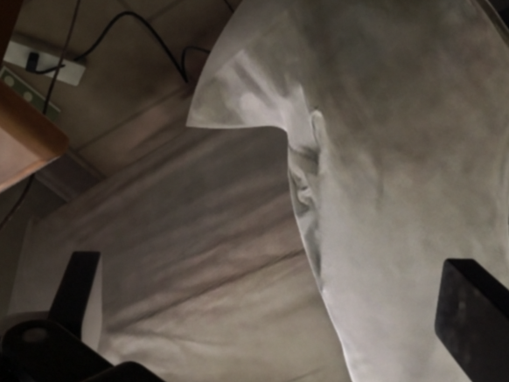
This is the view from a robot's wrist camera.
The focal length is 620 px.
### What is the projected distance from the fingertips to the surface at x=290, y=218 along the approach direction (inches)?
Still 15.8 in.

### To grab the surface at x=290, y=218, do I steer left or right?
Right, as far as I can tell.

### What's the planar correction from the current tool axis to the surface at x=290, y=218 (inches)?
Move the gripper 3.4 in right and 5.3 in down.

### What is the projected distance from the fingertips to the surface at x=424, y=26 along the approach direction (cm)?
24.3 cm ahead.

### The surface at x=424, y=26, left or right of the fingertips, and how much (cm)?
Roughly 13.4 cm right.

